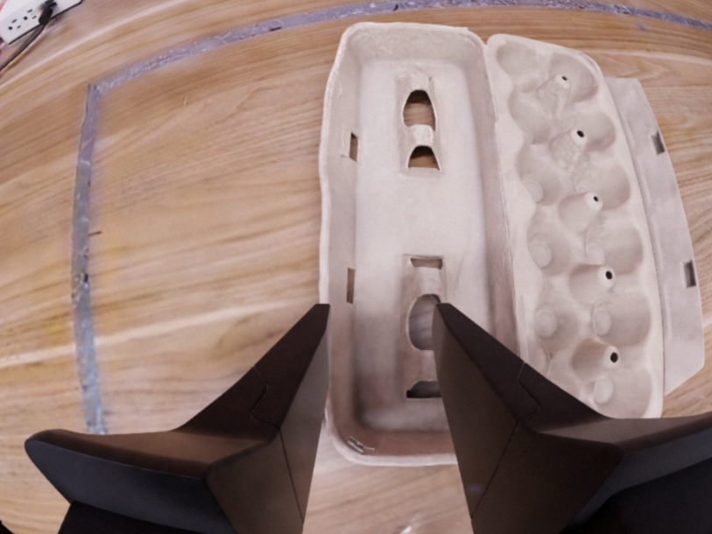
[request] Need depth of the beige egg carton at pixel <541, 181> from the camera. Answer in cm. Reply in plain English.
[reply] Around 25.2 centimetres.
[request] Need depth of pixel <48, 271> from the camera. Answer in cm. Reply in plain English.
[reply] Around 24.1 centimetres.
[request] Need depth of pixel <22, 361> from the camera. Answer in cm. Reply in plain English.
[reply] Around 22.3 centimetres.
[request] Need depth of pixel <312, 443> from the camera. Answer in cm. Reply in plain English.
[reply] Around 7.9 centimetres.
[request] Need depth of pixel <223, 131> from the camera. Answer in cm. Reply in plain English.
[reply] Around 26.8 centimetres.
